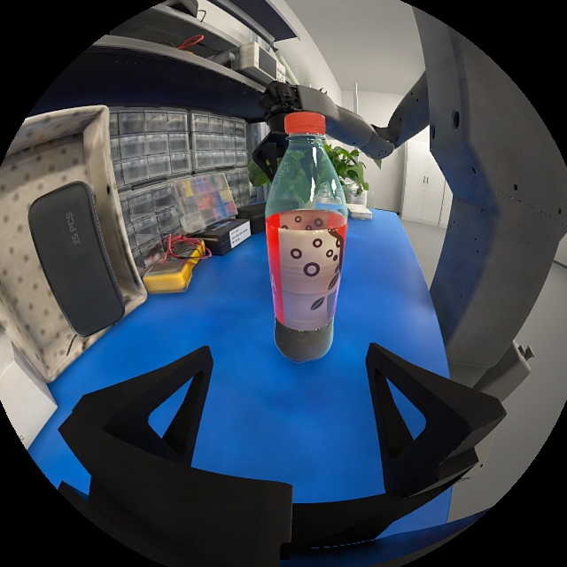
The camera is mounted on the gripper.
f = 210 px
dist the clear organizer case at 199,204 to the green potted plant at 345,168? A string stretched from the clear organizer case at 199,204 to the green potted plant at 345,168 would measure 51.4 cm.
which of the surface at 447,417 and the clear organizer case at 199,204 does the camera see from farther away Seen from the camera, of the surface at 447,417 and the clear organizer case at 199,204 the further one is the clear organizer case at 199,204.
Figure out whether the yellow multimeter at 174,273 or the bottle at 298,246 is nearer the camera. Of the bottle at 298,246 and the yellow multimeter at 174,273, the lower depth value goes to the bottle.
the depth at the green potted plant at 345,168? Measured from the camera, the green potted plant at 345,168 is 65.5 cm away.
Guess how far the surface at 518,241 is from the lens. The estimated depth of the surface at 518,241 from the camera is 15.0 cm.
